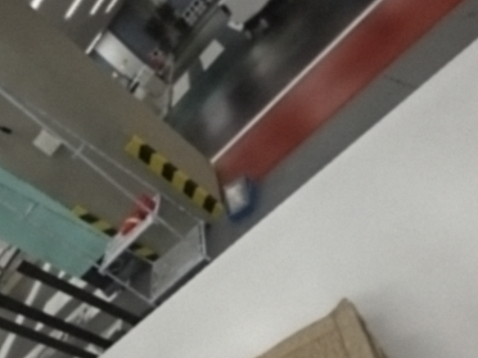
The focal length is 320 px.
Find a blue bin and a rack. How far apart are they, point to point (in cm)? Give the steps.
Blue bin: at (247, 207), depth ~ 195.5 cm
Rack: at (193, 257), depth ~ 206.2 cm
Gap across the image ~ 46.8 cm
Depth gap = 206.2 - 195.5 = 10.7 cm
Straight-line distance = sqrt(gap across the image**2 + depth gap**2) = sqrt(46.8**2 + 10.7**2) = 48.0 cm
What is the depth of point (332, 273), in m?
0.335
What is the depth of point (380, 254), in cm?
30.6
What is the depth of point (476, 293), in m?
0.233
